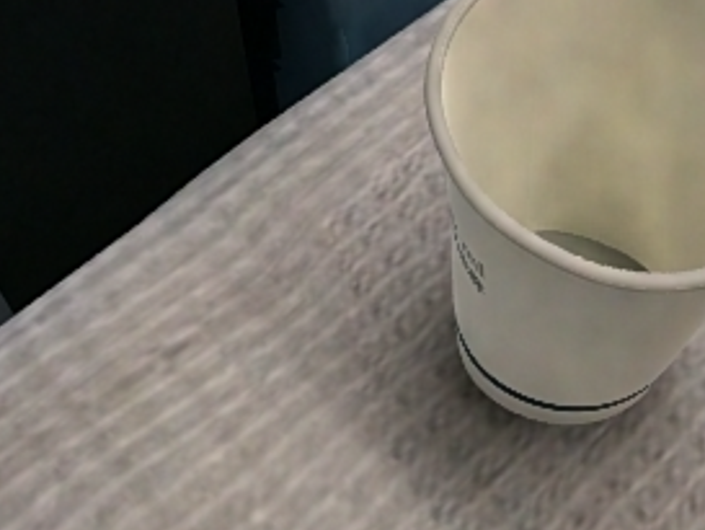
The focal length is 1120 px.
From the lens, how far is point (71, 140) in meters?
0.451

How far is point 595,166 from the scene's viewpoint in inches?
10.20

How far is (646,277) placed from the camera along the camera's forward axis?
17.6cm

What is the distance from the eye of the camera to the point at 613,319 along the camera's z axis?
195mm

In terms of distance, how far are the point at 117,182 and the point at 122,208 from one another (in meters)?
0.017

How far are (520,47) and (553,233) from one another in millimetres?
62

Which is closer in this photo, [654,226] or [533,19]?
[533,19]

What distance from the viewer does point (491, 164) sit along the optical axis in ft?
0.823

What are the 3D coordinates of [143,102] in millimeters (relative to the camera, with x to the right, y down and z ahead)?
(-84, -65, 467)

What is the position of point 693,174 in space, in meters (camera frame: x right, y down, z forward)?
(0.074, -0.019, 0.240)

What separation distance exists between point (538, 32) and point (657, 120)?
34mm

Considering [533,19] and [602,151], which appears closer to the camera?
[533,19]

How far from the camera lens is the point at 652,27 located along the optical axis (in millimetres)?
226

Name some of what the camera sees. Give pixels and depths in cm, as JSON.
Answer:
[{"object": "white paper cup", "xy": [626, 81], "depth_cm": 23.8}]

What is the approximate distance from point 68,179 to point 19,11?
88 millimetres

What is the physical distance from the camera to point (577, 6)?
226 millimetres

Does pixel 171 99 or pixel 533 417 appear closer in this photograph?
pixel 533 417

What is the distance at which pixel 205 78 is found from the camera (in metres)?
0.486
